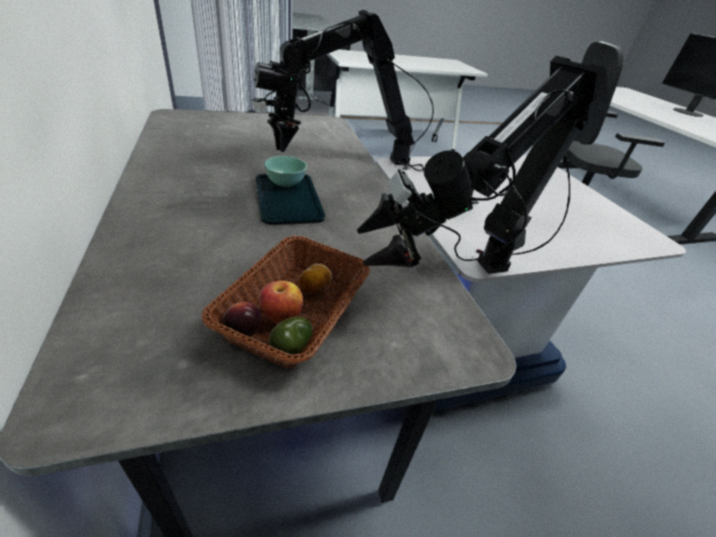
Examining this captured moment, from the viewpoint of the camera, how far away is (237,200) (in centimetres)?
100.6

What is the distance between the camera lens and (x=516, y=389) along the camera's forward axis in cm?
146.5

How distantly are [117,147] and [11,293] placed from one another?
653 millimetres

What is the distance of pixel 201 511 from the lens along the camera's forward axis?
1080mm

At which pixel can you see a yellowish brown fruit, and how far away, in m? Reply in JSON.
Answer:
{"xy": [308, 278], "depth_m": 0.706}

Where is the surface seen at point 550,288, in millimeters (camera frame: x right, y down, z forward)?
(636, 66, 1230)

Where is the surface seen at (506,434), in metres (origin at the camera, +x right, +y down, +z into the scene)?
(0.552, 0.618, 1.382)

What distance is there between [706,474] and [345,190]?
1.651m

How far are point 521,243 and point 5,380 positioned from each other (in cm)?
91.7

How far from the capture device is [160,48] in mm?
1763

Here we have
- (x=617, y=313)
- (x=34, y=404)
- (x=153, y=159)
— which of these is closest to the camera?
(x=34, y=404)

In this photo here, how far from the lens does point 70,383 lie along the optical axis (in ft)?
1.792

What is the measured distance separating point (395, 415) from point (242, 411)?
3.158ft

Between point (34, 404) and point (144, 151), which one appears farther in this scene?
point (144, 151)

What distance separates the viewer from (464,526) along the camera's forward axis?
1.131m

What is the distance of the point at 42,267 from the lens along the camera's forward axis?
2.019 ft

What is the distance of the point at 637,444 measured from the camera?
141.7 cm

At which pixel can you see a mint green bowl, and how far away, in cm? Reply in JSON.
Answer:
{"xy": [282, 174], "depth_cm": 102.8}

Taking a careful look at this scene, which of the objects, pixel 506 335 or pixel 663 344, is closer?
pixel 506 335
